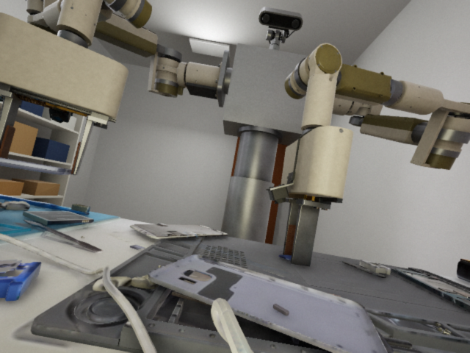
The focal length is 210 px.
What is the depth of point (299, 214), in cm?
29.6
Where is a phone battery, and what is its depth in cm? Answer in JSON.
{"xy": [62, 220], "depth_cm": 27.3}
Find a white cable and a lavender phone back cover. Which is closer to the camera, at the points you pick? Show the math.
White cable: at (134, 323), depth ≈ 9.8 cm
Lavender phone back cover: at (251, 295), depth ≈ 14.7 cm
Compare the depths: 9.8 < 14.7
Closer to the camera: white cable
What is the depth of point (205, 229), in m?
0.397
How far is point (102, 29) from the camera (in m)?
0.610
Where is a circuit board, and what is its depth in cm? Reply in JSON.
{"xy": [461, 299], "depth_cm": 24.9}
